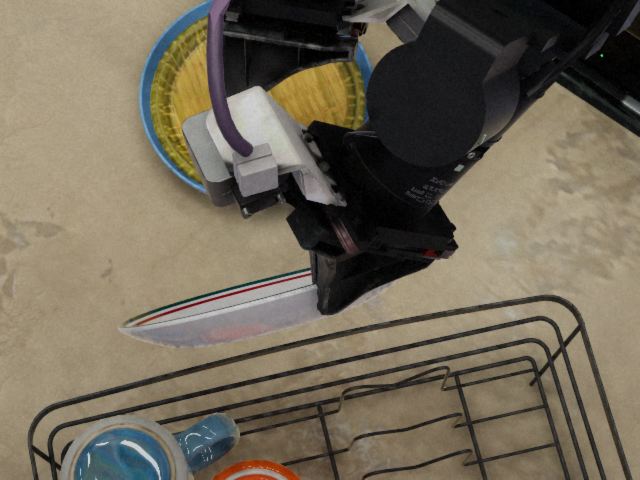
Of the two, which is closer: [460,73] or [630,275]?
[460,73]

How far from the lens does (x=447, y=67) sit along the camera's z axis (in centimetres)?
59.2

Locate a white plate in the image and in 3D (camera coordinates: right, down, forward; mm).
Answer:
(224,309), at (-54, 40, 778)

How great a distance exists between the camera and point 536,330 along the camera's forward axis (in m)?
1.097

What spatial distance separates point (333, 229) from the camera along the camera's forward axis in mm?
688

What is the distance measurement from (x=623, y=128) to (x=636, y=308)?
6.34 inches

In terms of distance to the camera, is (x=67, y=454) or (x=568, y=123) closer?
(x=67, y=454)

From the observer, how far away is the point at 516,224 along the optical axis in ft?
3.704

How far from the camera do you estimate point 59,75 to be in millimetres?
1166

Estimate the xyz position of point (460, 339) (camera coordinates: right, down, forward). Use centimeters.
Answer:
(11.2, 8.0, 109.3)

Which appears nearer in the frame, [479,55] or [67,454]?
[479,55]

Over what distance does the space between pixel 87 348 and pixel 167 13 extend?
12.12 inches

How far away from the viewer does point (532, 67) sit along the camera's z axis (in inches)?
25.53

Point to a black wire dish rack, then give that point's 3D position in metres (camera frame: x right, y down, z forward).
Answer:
(388,371), at (0.051, 0.099, 1.025)

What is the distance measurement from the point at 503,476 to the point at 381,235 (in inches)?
16.65

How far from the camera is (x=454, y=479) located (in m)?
1.053

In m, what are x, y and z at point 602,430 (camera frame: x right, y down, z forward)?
(0.221, 0.149, 1.069)

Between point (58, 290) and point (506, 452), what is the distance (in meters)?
0.378

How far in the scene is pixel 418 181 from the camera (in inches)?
27.10
